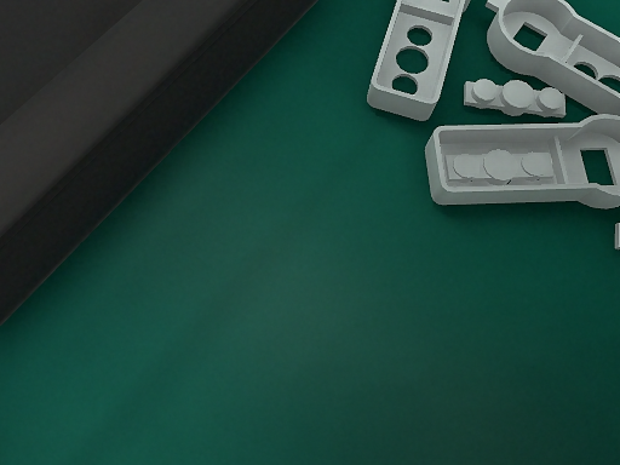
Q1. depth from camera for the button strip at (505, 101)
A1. 123 mm

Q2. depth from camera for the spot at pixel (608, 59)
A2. 131 mm

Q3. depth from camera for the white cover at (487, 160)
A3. 117 mm

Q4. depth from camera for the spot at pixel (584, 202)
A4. 118 mm

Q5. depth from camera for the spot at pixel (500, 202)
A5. 117 mm

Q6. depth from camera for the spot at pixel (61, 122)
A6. 97 mm

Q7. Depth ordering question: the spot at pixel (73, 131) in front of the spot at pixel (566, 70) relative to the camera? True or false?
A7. True

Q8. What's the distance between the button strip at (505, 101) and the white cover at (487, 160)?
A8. 19 mm

